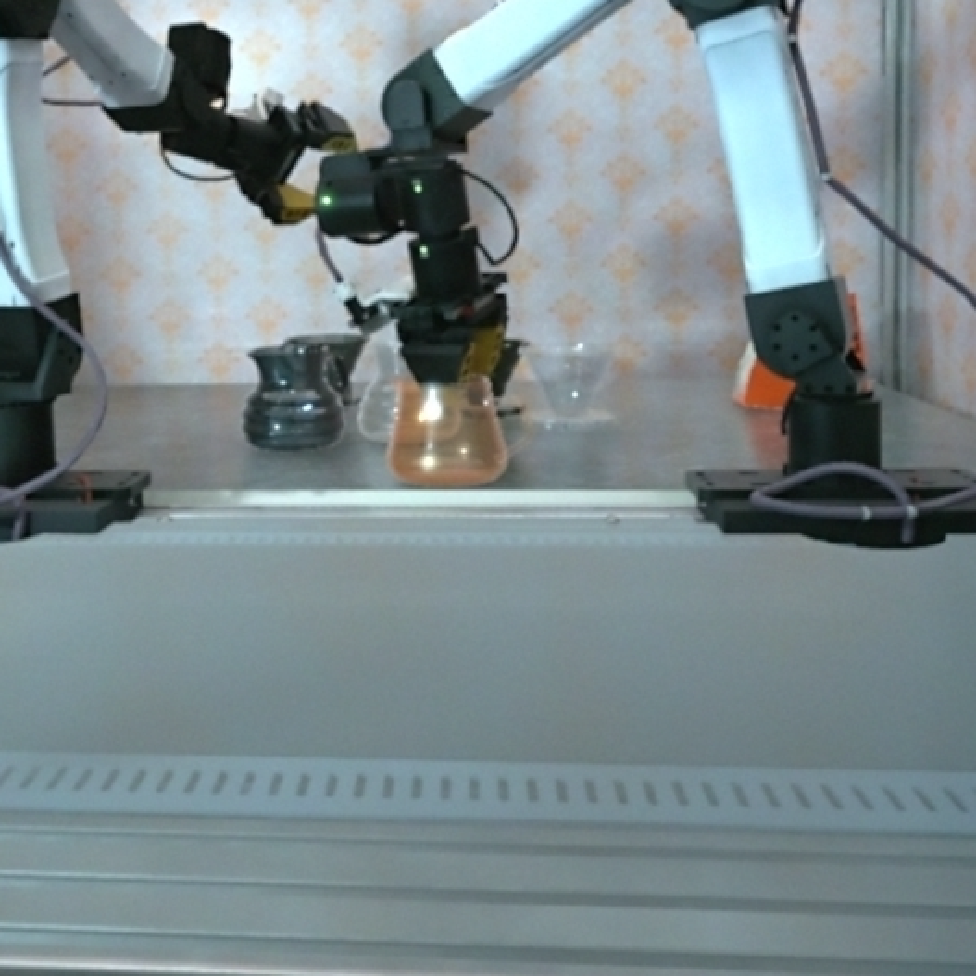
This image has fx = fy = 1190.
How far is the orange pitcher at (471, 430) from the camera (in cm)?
98.7
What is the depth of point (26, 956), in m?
0.354
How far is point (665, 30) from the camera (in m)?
1.599
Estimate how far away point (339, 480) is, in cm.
101.2
